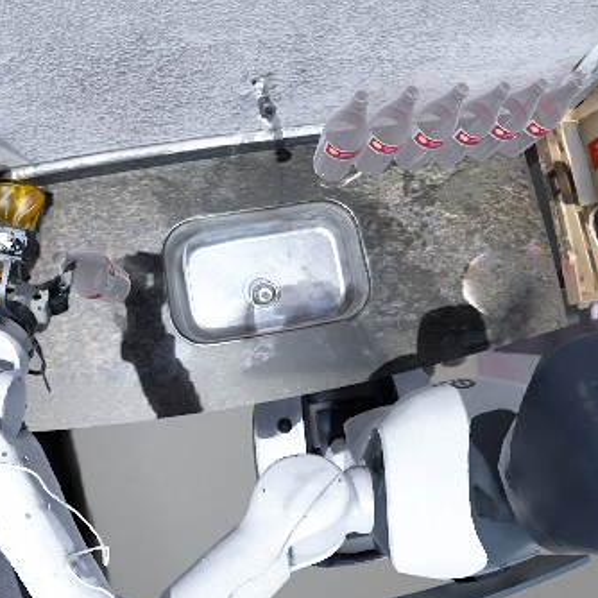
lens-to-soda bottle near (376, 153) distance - 956mm
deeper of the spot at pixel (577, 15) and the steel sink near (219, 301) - the steel sink near (219, 301)
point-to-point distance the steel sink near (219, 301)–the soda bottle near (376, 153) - 500mm
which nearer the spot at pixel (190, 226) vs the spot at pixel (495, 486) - the spot at pixel (495, 486)
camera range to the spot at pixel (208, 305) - 1181mm
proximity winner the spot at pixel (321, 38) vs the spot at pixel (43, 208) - the spot at pixel (321, 38)
